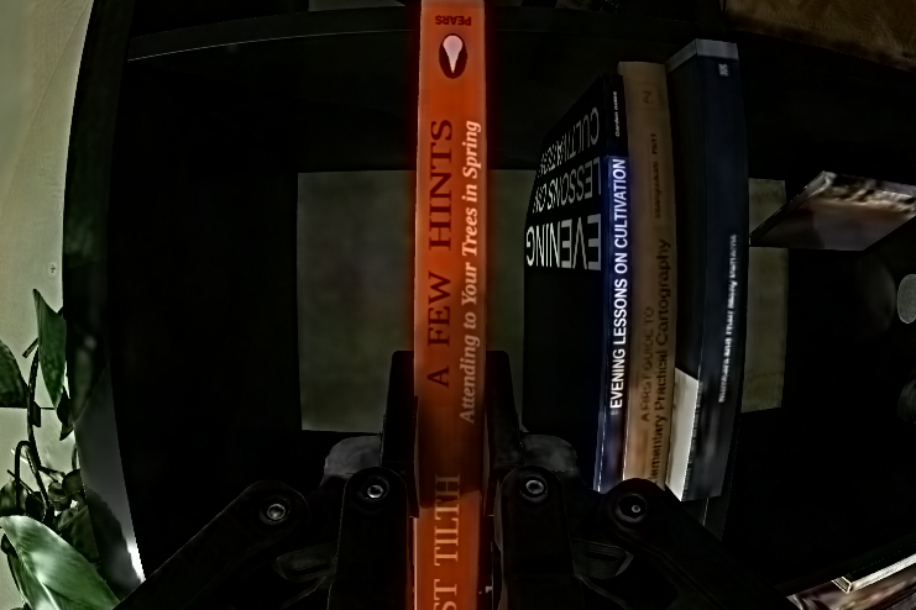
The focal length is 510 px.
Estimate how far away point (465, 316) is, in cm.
11.3
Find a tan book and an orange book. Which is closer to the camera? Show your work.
Tan book: at (650, 169), depth ≈ 24.7 cm
Orange book: at (461, 91), depth ≈ 11.7 cm
Compare the depths: 11.7 < 24.7
Closer: orange book
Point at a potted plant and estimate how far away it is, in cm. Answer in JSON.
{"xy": [35, 548], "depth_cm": 21.1}
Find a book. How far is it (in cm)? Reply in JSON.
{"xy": [581, 177], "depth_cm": 28.5}
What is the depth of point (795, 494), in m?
0.35
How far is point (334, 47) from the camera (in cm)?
26.3
